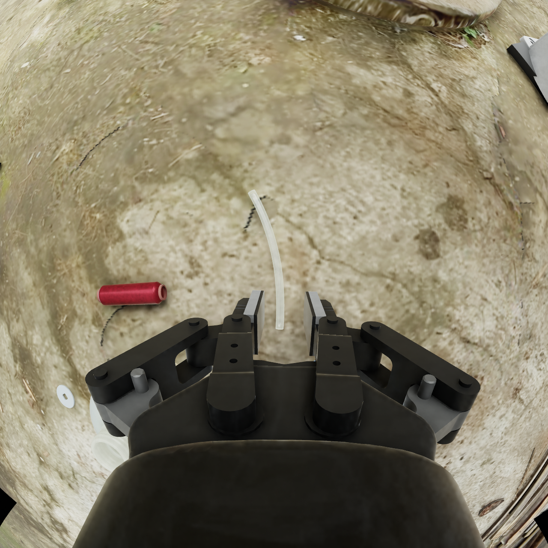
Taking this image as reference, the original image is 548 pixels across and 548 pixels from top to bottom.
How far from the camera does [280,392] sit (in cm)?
7.4

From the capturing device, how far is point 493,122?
6.72 inches

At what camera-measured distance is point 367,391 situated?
73 millimetres

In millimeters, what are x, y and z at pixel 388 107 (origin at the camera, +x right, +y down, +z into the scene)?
(91, -132, 175)

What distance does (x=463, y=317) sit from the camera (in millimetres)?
178

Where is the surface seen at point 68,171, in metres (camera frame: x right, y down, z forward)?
(-0.186, -0.093, 0.184)

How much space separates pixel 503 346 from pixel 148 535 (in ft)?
0.905

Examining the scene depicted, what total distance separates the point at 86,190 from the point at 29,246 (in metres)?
0.091

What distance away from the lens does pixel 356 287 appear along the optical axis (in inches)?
7.10

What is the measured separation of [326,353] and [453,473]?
26.6 centimetres

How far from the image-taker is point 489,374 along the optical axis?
0.179 metres

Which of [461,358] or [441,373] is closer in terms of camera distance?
[441,373]

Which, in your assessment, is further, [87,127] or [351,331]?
[87,127]

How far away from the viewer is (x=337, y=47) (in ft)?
0.570

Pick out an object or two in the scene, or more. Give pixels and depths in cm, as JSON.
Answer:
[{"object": "clear tube", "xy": [254, 200], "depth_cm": 17.5}, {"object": "red thread spool", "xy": [131, 292], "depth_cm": 16.9}]

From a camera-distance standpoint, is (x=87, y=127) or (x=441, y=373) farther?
(x=87, y=127)

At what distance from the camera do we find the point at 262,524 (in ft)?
0.059

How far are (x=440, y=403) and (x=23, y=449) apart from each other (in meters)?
0.461
